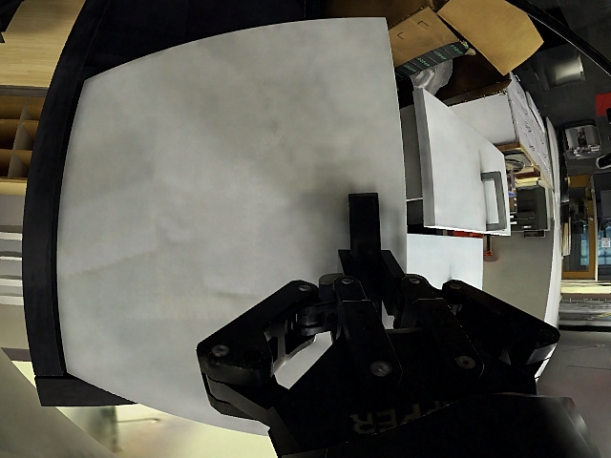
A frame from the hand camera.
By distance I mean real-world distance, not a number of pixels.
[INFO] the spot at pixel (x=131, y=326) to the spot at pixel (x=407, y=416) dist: 0.228 m
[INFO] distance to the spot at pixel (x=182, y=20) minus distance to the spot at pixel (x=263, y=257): 0.136 m
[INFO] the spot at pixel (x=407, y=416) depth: 0.060 m
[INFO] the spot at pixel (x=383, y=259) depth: 0.154 m
